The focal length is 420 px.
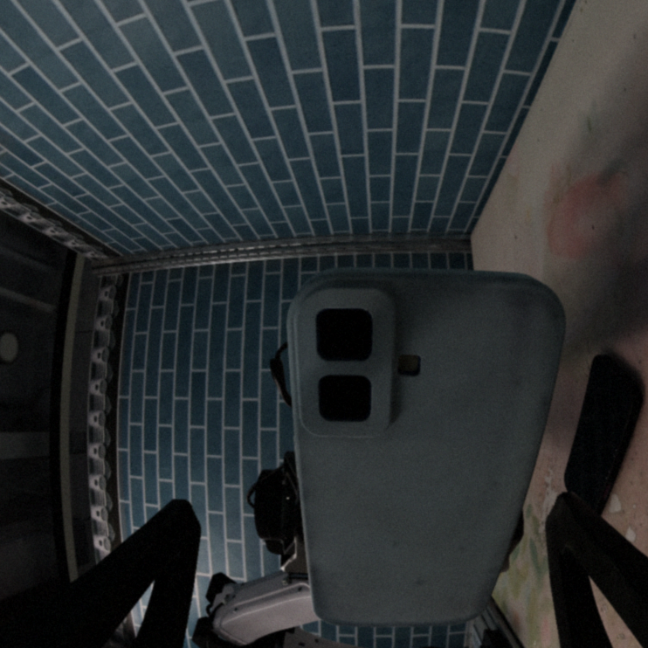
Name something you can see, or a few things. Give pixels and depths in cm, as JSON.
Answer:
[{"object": "black phone case", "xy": [635, 395], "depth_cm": 24.2}]

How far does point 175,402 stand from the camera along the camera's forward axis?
88.9cm

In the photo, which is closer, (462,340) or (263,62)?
(462,340)

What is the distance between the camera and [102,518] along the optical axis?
0.85 metres

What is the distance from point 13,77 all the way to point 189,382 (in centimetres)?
70.1

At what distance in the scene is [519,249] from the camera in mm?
532

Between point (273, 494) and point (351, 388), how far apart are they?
208mm

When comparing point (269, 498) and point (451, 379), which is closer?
point (451, 379)

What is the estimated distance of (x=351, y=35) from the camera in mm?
370

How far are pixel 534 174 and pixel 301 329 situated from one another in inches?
18.78

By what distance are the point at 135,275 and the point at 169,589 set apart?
39.99 inches

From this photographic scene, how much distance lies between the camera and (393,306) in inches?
3.89

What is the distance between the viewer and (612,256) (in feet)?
0.95

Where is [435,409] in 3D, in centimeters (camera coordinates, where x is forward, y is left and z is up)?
(10.9, -3.0, -2.3)

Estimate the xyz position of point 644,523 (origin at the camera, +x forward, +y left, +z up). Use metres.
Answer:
(0.218, -0.236, -0.143)

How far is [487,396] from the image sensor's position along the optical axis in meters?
0.11

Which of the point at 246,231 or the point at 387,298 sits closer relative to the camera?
the point at 387,298

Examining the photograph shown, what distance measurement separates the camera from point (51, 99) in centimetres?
40.7
